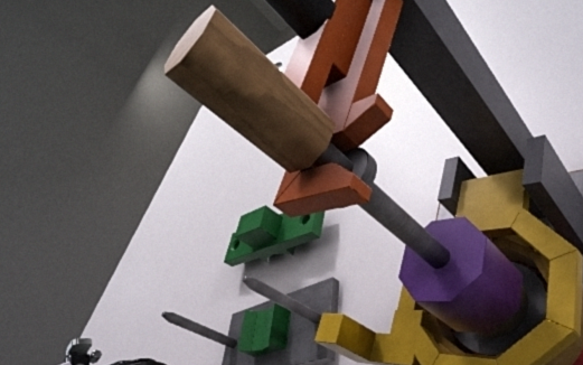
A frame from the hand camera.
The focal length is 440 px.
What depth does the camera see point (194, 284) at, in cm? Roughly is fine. Approx. 56 centimeters.
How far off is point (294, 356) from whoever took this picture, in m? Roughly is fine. Approx. 0.34 meters.
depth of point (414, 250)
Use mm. Approx. 155 millimeters.
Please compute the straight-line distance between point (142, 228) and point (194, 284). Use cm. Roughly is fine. Approx. 32 centimeters.
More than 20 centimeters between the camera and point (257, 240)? Yes.
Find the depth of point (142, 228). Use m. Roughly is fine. Approx. 0.83 meters.
